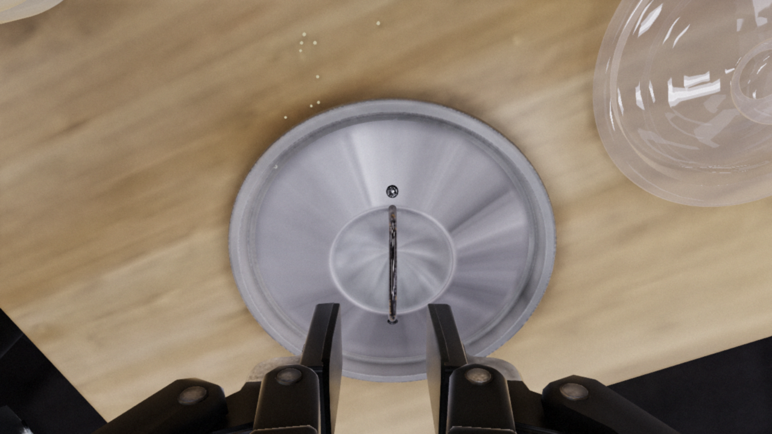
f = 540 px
The in-plane displacement between the gripper axis and the point at (511,11) amounts to 4 cm to the right and 9 cm up.
Distance from the claw tips to the point at (660,343) is estimated at 14 cm.
As shown by the wrist cam, the gripper reaches the point at (409,175) in aim by moving up.
The remaining forward travel before the fingers are even with the point at (409,175) is 4 cm.
Looking down the gripper's axis, the fingertips are behind the point at (511,11) by 3 cm.
